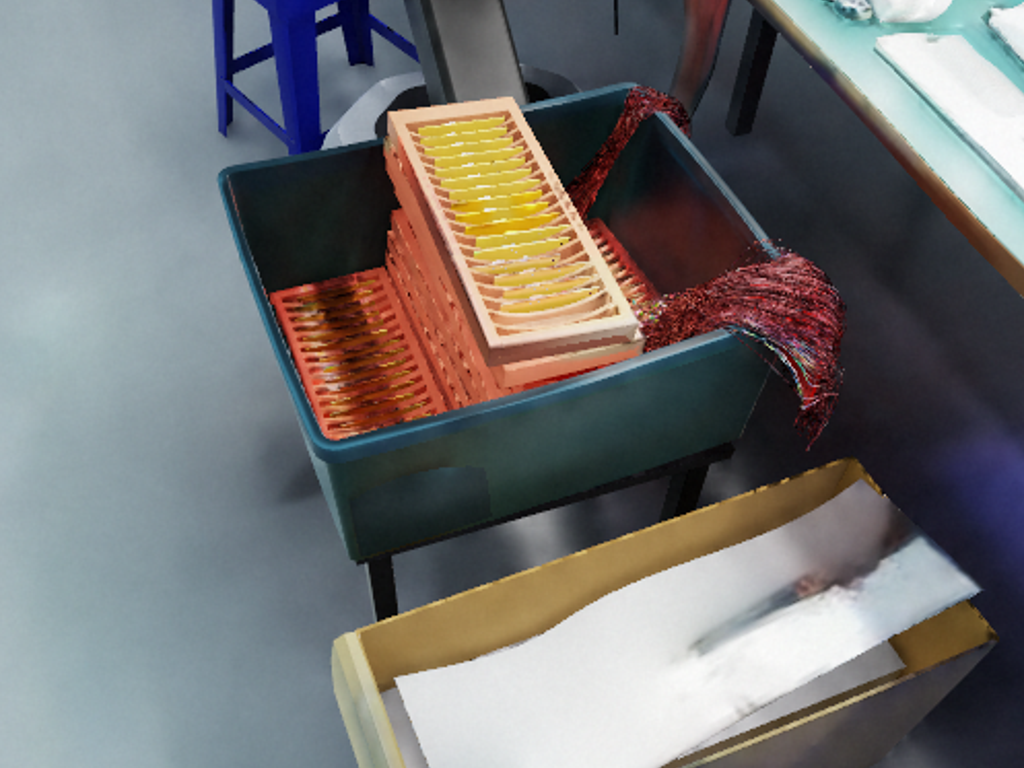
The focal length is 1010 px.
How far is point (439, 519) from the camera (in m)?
1.104
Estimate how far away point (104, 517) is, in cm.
160.9
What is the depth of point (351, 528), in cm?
106.0
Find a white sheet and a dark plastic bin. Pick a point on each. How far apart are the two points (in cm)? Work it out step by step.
White sheet: at (643, 649), depth: about 115.7 cm
Dark plastic bin: at (308, 233), depth: about 124.9 cm
Difference across the image: about 63.1 cm
Depth difference = 124.9 - 115.7 = 9.2 cm
Distance = sqrt(difference across the image^2 + depth difference^2) = sqrt(63.1^2 + 9.2^2) = 63.8 cm
